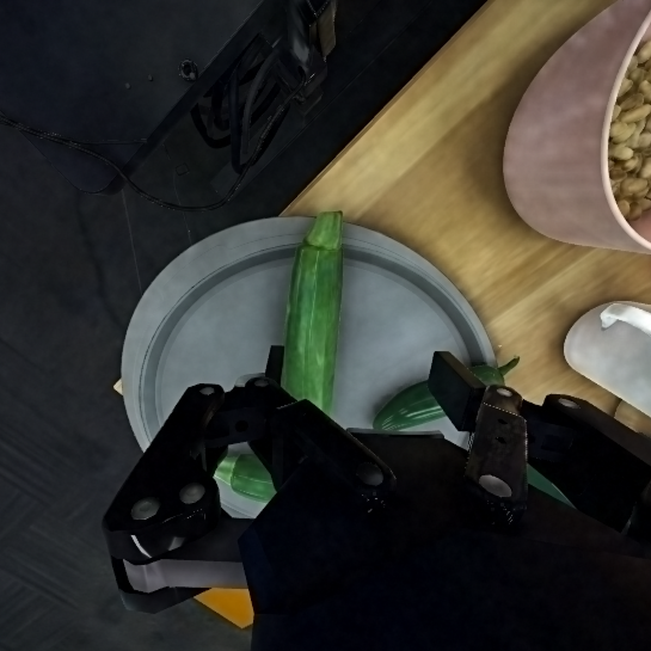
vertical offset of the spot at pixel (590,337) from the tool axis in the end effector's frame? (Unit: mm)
down by 11
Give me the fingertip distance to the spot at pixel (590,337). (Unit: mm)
198
